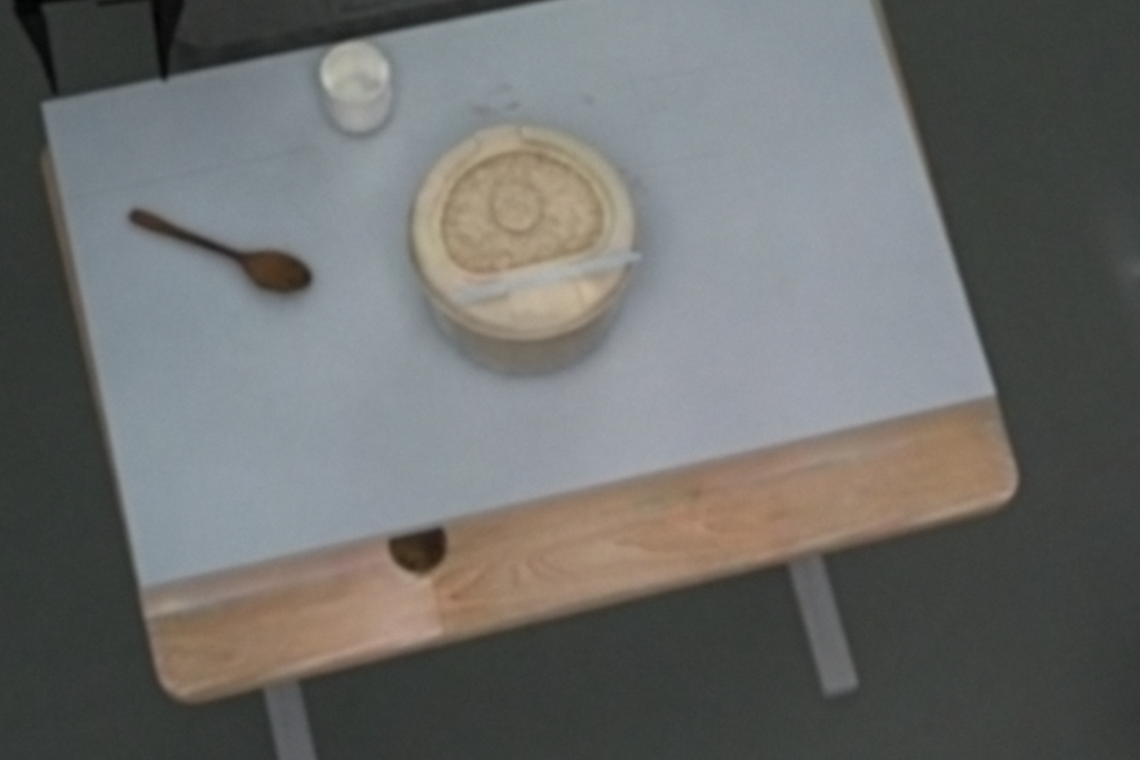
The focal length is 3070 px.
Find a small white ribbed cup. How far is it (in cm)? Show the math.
Pixel: (355, 102)
Edge pixels: (351, 42), (361, 132)
Size in pixels = sqrt((361 - 351)^2 + (132 - 42)^2) = 91 px
True size: about 8.6 cm
Distance from the camera = focal length * true size / size in pixels = 3070 * 8.6 / 91 = 290.1 cm
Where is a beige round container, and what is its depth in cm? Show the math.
Pixel: (552, 332)
Edge pixels: (474, 134), (580, 353)
Size in pixels = sqrt((580 - 474)^2 + (353 - 134)^2) = 243 px
True size: about 22.0 cm
Distance from the camera = focal length * true size / size in pixels = 3070 * 22.0 / 243 = 277.9 cm
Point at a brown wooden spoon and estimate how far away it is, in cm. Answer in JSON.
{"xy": [289, 270], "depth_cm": 284.8}
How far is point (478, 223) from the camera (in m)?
2.74
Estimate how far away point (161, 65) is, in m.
2.60
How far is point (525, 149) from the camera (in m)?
2.76
